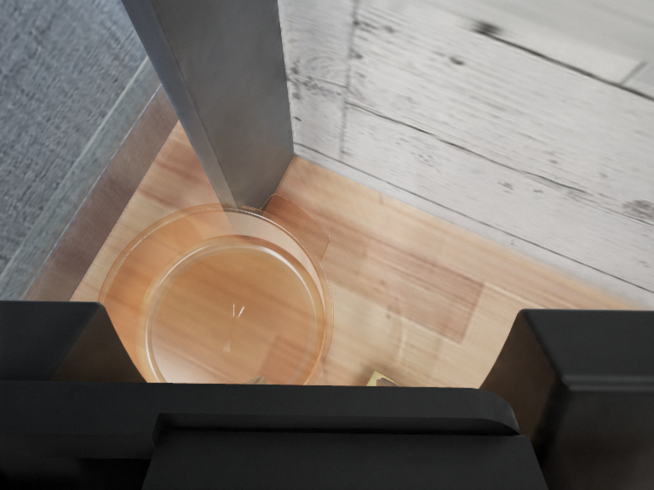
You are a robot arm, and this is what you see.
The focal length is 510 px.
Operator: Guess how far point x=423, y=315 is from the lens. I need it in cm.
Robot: Maybe 22.3 centimetres.
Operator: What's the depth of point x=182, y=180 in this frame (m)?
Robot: Maybe 0.239 metres.
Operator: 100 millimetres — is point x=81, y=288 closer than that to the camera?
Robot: no
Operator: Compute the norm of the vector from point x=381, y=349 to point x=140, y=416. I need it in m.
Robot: It's about 0.187 metres.
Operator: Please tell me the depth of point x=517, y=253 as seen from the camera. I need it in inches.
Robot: It's about 9.1 inches away.
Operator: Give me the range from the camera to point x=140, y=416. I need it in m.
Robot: Around 0.039 metres.
